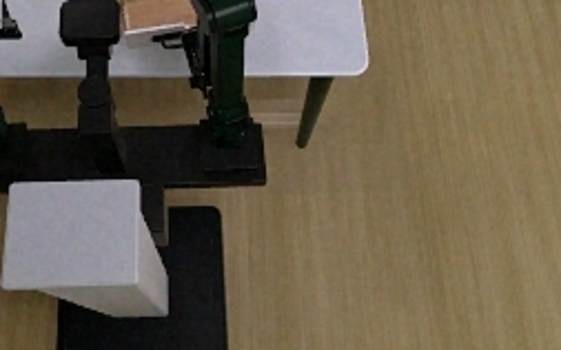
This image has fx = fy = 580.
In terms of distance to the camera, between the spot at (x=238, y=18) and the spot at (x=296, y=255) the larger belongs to the spot at (x=296, y=255).
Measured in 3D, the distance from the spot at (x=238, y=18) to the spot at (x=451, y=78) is 1.72 m.
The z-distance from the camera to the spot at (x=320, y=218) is 2.23 m.
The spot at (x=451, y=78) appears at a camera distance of 2.46 m.
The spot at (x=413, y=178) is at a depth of 2.32 m.
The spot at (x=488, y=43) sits 2.53 m from the camera.
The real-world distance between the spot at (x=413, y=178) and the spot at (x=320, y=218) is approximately 0.39 m.
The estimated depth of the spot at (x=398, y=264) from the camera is 2.22 m.
